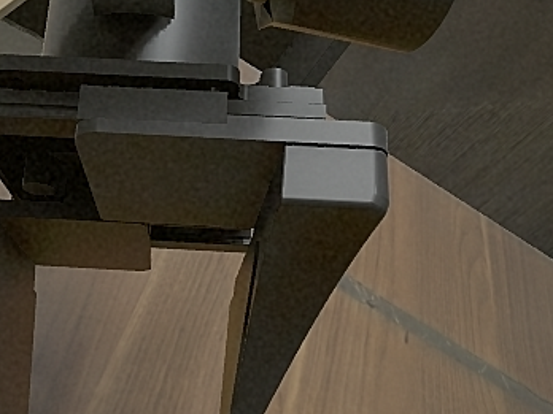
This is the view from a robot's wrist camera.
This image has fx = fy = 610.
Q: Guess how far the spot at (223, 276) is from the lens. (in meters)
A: ~0.400 meters
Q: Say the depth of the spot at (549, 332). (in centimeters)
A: ~58.9 centimeters
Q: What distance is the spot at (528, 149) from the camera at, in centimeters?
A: ~195.2 centimeters
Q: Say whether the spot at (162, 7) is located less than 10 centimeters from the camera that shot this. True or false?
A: false
